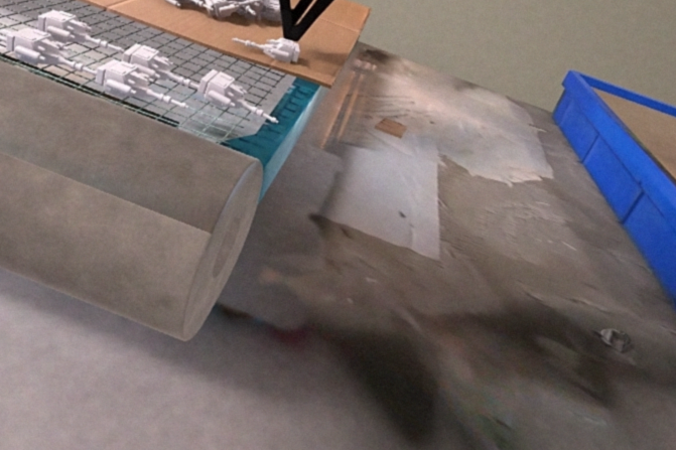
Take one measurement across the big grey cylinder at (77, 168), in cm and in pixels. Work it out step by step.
Real span ≈ 9.3 cm
Endpoints: (34, 281), (103, 100)
Span in pixels = √((103 - 34)² + (281 - 100)²) = 194 px
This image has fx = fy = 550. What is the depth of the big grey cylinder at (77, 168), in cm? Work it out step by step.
Depth = focal length · real span / span in pixels = 550 · 9.3 / 194 = 26.4 cm
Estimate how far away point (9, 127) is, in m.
0.249
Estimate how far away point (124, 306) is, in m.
0.253
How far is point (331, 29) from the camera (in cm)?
72.6
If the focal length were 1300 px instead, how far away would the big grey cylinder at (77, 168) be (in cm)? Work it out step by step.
Depth = focal length · real span / span in pixels = 1300 · 9.3 / 194 = 62.3 cm
